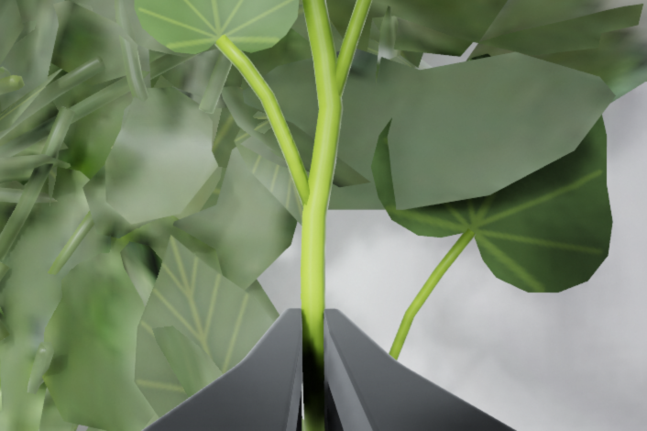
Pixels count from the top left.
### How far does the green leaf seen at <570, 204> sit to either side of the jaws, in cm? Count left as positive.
-7.7

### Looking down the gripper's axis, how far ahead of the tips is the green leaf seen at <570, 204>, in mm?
59

